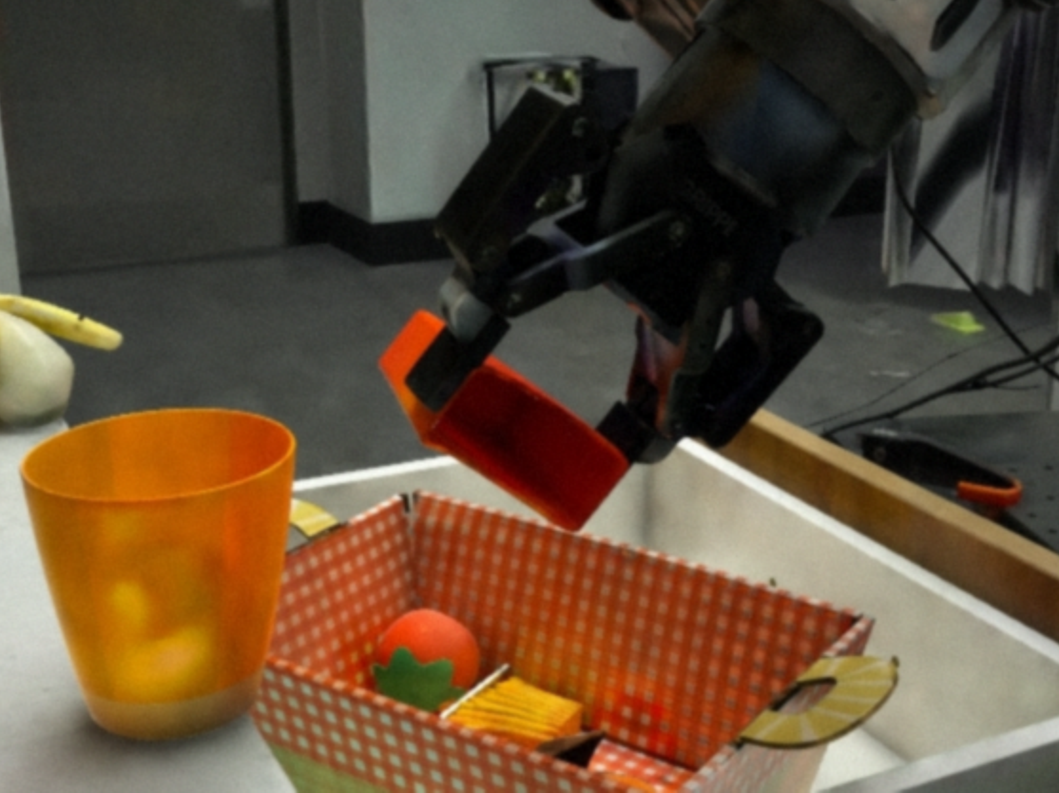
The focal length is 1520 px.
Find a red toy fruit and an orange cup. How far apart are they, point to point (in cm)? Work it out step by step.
Red toy fruit: at (419, 670), depth ≈ 73.8 cm
Orange cup: at (170, 550), depth ≈ 41.8 cm
Difference in the image plane ≈ 10.2 cm
Depth difference = 73.8 - 41.8 = 32.0 cm
Total distance = sqrt(difference in the image plane^2 + depth difference^2) = sqrt(10.2^2 + 32.0^2) = 33.6 cm
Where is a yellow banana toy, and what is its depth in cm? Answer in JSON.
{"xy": [16, 373], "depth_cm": 70.7}
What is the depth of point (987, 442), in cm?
109.6
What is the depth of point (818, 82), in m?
0.46
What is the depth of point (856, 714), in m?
0.56
